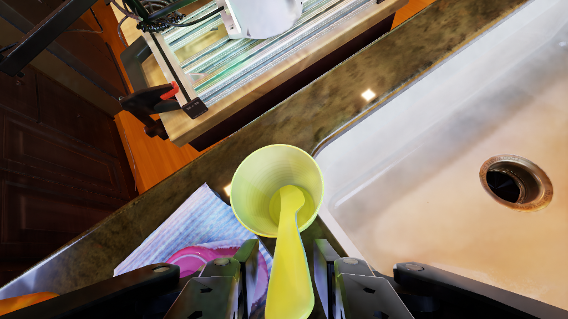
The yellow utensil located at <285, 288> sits 96 mm from the camera.
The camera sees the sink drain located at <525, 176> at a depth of 434 mm.
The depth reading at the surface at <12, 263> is 617 mm.
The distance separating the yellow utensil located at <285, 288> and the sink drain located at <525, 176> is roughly 595 mm.
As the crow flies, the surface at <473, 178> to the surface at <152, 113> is 654 mm.
